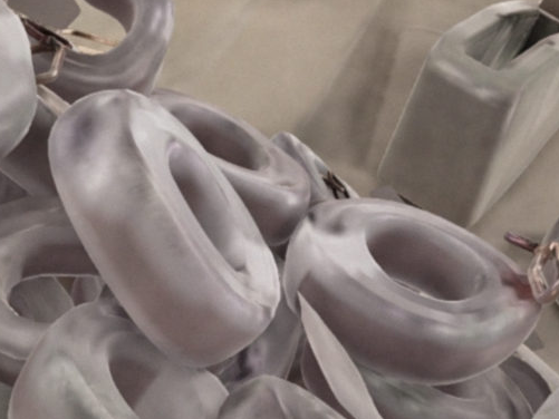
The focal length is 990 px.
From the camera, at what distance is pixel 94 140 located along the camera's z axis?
291mm

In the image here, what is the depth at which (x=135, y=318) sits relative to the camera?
0.283m

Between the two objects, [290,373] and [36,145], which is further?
[290,373]

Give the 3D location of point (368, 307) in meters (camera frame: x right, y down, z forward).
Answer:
(0.031, 0.034, 0.350)

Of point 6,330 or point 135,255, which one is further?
point 6,330

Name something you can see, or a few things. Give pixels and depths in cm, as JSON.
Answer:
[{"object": "grey tape dispenser", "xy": [450, 143], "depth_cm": 55.7}, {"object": "strap coil", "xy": [137, 150], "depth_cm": 29.1}]

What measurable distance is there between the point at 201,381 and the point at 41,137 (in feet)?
0.330

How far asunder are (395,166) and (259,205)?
0.730 ft

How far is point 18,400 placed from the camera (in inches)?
10.81

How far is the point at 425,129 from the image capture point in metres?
0.563

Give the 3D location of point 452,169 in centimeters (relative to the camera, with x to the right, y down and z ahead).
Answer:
(9.8, -2.3, 56.5)

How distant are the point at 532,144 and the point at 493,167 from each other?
6.9cm

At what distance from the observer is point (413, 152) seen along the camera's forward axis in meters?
0.575

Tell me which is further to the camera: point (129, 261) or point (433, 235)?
point (433, 235)

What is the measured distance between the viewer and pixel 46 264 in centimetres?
35.5

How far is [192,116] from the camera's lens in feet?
1.433

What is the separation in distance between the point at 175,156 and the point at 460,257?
0.134m

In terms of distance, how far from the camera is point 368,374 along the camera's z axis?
38.9 cm
